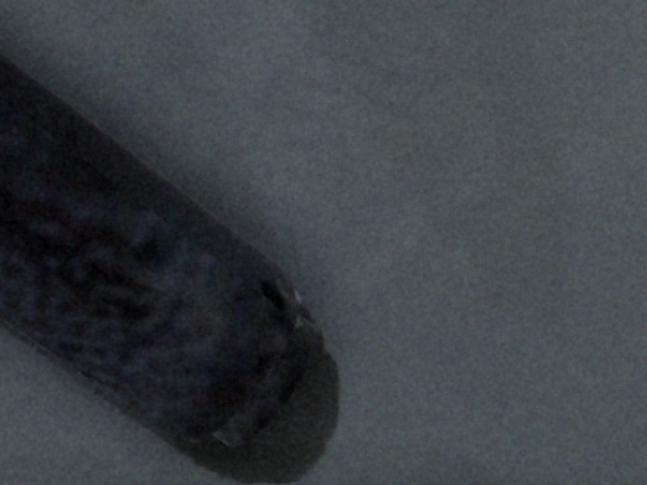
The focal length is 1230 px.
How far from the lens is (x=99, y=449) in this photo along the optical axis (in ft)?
0.36

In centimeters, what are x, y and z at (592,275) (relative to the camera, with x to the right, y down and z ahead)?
(2.4, 0.3, 11.0)

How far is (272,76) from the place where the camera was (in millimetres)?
101

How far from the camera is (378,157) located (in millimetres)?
104

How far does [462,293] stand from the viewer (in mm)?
109

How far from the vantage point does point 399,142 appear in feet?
0.34

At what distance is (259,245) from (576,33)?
0.105ft

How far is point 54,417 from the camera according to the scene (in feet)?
0.36

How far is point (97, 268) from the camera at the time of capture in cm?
8.8

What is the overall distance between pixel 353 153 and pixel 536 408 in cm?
2.9

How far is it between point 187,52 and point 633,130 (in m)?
0.04

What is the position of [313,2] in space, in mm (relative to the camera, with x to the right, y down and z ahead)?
(-1, -20, 100)

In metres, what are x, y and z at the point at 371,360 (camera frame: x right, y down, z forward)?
(0.004, 0.010, 0.110)

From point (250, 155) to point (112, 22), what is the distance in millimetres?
16

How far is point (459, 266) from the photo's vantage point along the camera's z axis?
0.11 meters

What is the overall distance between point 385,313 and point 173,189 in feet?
0.08

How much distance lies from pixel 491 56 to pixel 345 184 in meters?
0.02

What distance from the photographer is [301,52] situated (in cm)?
10.1
